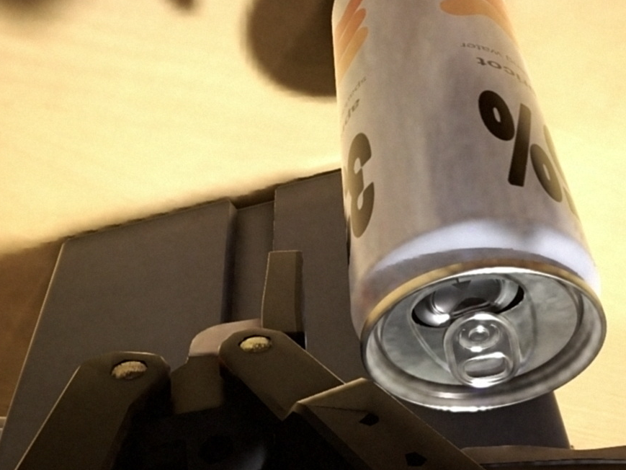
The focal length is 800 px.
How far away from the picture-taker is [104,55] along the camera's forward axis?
292mm

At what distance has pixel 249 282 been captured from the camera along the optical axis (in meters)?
0.315

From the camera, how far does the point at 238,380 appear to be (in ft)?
0.375

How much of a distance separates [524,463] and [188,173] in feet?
0.837

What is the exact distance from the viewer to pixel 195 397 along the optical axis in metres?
0.118

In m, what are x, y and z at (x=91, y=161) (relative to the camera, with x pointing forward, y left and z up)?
(0.329, 0.092, 0.030)

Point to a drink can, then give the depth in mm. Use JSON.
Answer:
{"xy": [446, 293], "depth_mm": 180}

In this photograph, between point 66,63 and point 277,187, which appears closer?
point 66,63

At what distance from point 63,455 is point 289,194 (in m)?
0.241

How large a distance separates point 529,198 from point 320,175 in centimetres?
17.0

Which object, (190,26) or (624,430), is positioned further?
(624,430)

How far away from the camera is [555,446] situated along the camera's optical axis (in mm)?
225

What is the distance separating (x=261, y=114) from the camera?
31.4 cm

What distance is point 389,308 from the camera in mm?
169

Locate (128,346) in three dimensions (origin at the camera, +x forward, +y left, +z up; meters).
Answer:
(0.300, 0.070, -0.042)

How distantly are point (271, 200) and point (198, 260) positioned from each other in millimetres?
46

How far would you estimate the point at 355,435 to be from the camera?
92 millimetres

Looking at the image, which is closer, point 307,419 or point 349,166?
point 307,419
